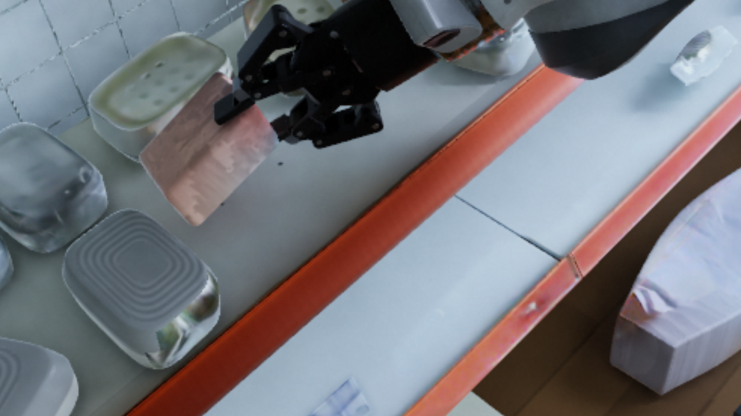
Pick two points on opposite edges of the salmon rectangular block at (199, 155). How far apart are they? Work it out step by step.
Real size ≈ 9.2 cm
Edge pixels: (163, 192), (245, 110)
Size in pixels = √((245 − 163)² + (192 − 110)²) = 116 px
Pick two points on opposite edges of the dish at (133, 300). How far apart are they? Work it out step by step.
Real size ≈ 8.8 cm
Edge pixels: (99, 328), (183, 244)
Size in pixels = √((183 − 99)² + (328 − 244)²) = 119 px
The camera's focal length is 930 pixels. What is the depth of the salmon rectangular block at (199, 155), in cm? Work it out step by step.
Distance = focal length × real size / size in pixels = 930 × 9.2 / 116 = 73.8 cm
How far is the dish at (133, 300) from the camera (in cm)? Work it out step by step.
Distance = focal length × real size / size in pixels = 930 × 8.8 / 119 = 68.8 cm
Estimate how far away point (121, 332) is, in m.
0.670
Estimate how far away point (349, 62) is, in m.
0.698
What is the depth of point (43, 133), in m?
0.824
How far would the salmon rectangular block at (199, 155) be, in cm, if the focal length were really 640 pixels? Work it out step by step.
Distance = focal length × real size / size in pixels = 640 × 9.2 / 116 = 50.8 cm
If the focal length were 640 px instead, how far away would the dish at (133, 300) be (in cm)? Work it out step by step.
Distance = focal length × real size / size in pixels = 640 × 8.8 / 119 = 47.3 cm
